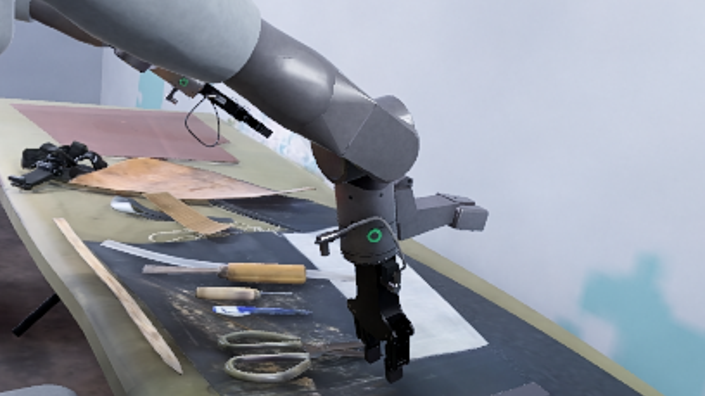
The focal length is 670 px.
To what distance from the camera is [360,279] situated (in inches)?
27.43

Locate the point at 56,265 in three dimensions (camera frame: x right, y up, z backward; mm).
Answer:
(-435, -100, -1042)

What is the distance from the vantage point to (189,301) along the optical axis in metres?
1.00

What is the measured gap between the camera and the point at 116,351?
82.6cm

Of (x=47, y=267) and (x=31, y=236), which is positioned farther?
(x=31, y=236)

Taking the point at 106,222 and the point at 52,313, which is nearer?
the point at 106,222

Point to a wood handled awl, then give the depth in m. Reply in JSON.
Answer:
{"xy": [249, 294], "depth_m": 1.034}

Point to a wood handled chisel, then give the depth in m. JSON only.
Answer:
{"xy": [287, 270], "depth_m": 1.105}

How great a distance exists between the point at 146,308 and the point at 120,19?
583 mm

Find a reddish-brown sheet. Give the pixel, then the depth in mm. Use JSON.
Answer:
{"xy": [171, 139], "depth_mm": 1943}

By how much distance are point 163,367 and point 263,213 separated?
678 mm

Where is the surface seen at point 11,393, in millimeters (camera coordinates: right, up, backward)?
(-578, -334, -1205)

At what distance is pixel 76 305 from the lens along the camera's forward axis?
0.94 meters

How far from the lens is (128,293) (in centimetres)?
97.2

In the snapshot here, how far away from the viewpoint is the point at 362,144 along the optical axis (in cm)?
56.3

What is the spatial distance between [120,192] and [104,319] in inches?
22.19

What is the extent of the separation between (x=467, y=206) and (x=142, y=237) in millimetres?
713

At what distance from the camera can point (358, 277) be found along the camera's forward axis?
699 mm

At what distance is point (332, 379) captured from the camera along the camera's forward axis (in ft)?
2.75

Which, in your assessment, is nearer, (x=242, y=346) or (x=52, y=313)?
(x=242, y=346)
